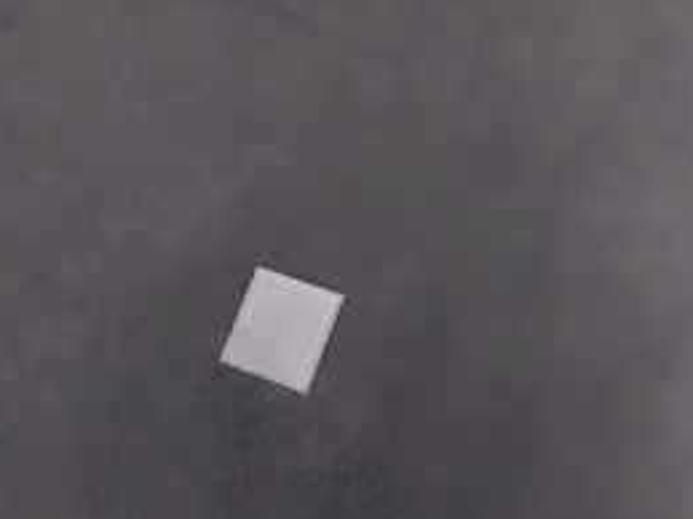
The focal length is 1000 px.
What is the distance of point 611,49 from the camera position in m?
0.22

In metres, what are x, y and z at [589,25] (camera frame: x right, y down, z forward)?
(0.054, -0.051, 0.224)

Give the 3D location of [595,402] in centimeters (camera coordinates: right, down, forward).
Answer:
(5.1, 3.0, 20.5)

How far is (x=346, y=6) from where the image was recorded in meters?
0.22

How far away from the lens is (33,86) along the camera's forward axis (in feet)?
0.70

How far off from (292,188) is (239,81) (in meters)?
0.03

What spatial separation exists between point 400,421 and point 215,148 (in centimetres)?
7.0

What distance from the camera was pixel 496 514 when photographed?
19.9cm

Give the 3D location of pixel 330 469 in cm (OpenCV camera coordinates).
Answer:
(-0.3, 4.3, 20.0)

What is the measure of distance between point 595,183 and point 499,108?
0.03 meters

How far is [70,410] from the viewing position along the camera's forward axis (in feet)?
0.66

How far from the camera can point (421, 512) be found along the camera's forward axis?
19.9cm

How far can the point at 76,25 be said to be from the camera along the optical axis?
0.22m

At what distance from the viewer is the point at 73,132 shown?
0.21 metres

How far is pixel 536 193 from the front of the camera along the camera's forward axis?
21.5cm
